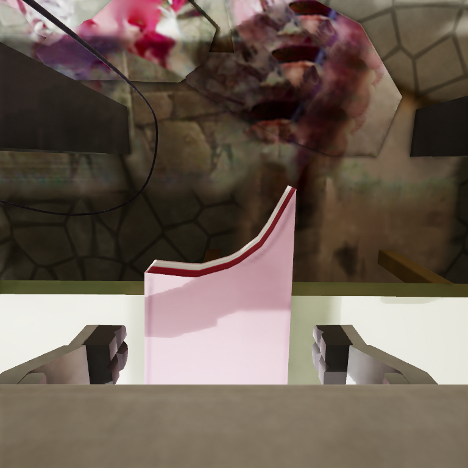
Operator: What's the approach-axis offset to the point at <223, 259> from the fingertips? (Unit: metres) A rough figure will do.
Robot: 0.02 metres
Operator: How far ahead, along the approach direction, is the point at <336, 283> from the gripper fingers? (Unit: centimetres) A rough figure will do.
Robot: 4 centimetres
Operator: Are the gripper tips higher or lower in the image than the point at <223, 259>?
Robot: lower
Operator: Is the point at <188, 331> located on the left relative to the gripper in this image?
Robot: yes
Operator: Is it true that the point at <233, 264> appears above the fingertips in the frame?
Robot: yes
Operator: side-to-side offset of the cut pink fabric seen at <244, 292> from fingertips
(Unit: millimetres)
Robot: right: 10 millimetres
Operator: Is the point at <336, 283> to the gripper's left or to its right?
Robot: right
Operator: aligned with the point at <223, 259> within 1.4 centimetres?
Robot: no
